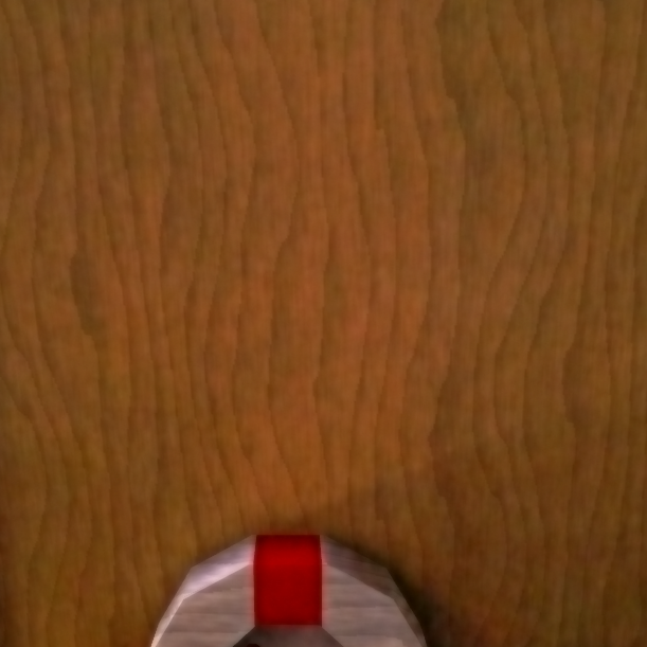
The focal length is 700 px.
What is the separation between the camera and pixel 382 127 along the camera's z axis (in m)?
0.112

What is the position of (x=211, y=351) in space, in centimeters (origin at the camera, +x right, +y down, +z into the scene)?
(-1.9, 0.5, 11.5)

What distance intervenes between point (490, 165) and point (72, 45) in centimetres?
6.6

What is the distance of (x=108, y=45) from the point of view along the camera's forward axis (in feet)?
0.353

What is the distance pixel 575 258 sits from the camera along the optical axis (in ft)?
0.386

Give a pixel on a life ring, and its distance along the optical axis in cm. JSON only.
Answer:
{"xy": [381, 625], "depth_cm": 11.1}

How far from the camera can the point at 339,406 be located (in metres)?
0.118

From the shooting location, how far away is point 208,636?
0.110 metres

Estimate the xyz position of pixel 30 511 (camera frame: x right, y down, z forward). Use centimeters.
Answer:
(-5.1, 3.3, 11.6)

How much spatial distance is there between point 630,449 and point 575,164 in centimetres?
4.8

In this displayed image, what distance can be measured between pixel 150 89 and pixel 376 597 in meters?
0.086

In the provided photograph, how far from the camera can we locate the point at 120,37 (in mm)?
108

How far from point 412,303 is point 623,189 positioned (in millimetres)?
37

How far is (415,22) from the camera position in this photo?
4.36 inches

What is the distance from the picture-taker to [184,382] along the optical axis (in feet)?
0.378
